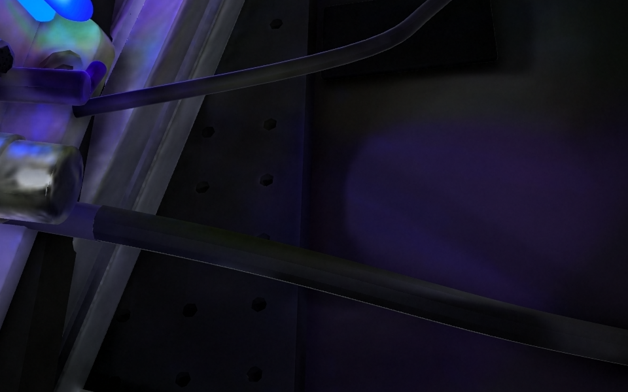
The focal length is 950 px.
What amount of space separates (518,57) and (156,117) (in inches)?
5.59

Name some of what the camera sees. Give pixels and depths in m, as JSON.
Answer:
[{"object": "loose cord", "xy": [106, 219], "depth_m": 0.281}]

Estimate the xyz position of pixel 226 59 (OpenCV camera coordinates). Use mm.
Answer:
(-36, -56, 390)

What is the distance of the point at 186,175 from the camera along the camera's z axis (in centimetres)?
36.5

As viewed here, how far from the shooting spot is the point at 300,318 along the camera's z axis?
327 millimetres

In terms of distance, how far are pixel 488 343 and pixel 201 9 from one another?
16.5 cm

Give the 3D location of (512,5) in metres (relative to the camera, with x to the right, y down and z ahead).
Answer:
(0.081, -0.077, 0.384)

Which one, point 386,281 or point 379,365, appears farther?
point 379,365

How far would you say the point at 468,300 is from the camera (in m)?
0.278

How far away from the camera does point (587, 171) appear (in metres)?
0.338

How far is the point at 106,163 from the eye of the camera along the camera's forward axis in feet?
1.048

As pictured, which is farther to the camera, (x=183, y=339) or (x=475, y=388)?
(x=183, y=339)

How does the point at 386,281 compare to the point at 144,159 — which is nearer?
the point at 386,281

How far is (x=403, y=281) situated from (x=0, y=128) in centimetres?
14.0

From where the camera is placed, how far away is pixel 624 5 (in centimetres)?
37.0

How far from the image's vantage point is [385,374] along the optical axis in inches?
12.52

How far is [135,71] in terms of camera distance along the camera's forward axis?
338 millimetres

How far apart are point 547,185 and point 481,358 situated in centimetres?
6.9
